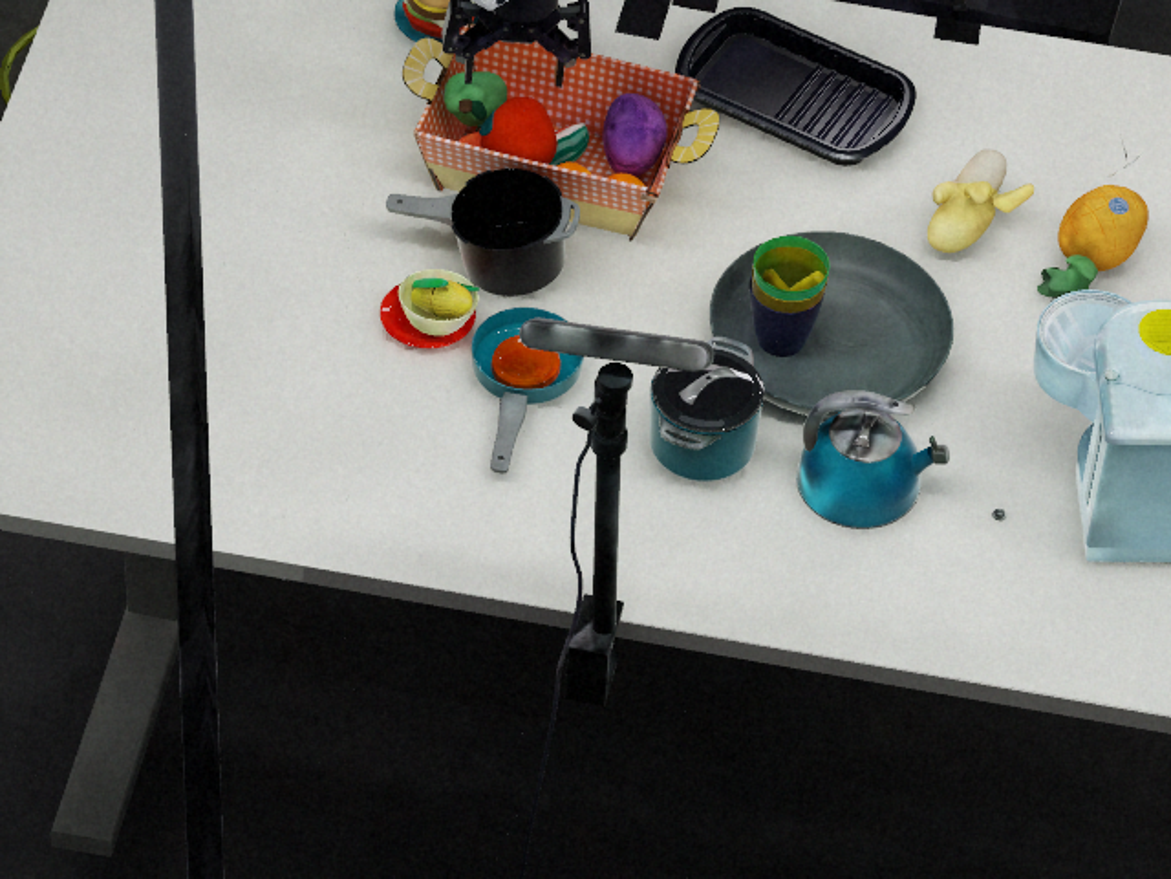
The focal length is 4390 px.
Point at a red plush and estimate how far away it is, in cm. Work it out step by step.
Pixel: (520, 140)
Endpoints: (488, 118), (556, 135)
Apparent span = √((556 − 488)² + (135 − 118)²) = 70 px
Actual span ≈ 7.2 cm
Depth = focal length × actual span ÷ apparent span = 4390 × 7.2 ÷ 70 = 451.5 cm
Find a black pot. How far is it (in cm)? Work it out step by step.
Pixel: (504, 257)
Endpoints: (460, 250), (528, 170)
Apparent span = √((528 − 460)² + (250 − 170)²) = 105 px
Actual span ≈ 11.3 cm
Depth = focal length × actual span ÷ apparent span = 4390 × 11.3 ÷ 105 = 472.4 cm
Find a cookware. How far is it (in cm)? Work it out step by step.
Pixel: (698, 405)
Endpoints: (660, 411), (760, 375)
Apparent span = √((760 − 660)² + (411 − 375)²) = 106 px
Actual span ≈ 11.1 cm
Depth = focal length × actual span ÷ apparent span = 4390 × 11.1 ÷ 106 = 459.7 cm
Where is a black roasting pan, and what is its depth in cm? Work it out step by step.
Pixel: (846, 107)
Endpoints: (688, 38), (899, 131)
Apparent span = √((899 − 688)² + (131 − 38)²) = 231 px
Actual span ≈ 25.8 cm
Depth = focal length × actual span ÷ apparent span = 4390 × 25.8 ÷ 231 = 490.3 cm
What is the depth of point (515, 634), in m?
5.21
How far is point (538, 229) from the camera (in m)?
4.57
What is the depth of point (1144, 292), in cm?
458.5
